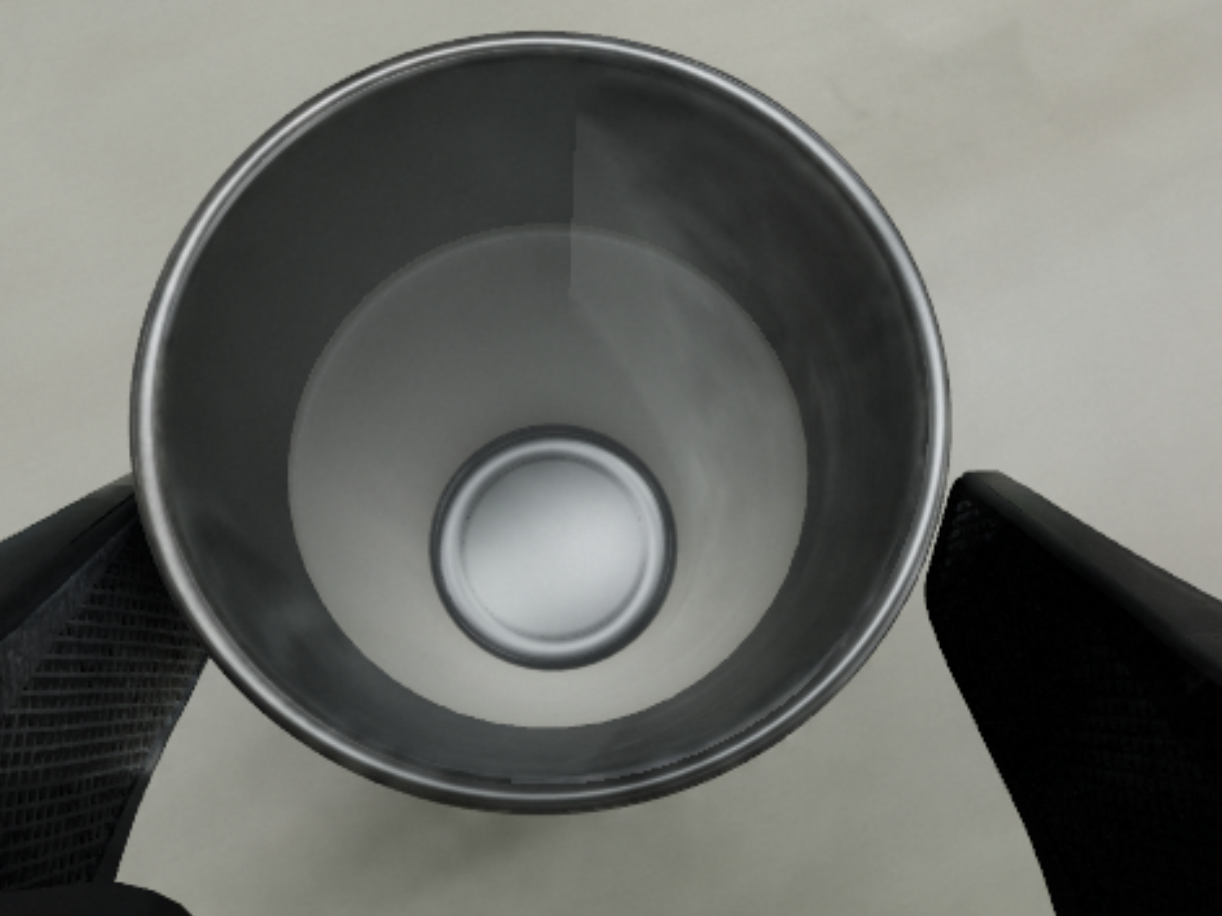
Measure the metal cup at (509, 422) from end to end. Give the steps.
Real span ≈ 8.7 cm
Edge pixels: (129, 422), (952, 422)
Span in pixels = 952 − 129 = 823 px
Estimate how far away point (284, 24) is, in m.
0.249
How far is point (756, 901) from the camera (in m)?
0.197
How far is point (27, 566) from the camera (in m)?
0.087
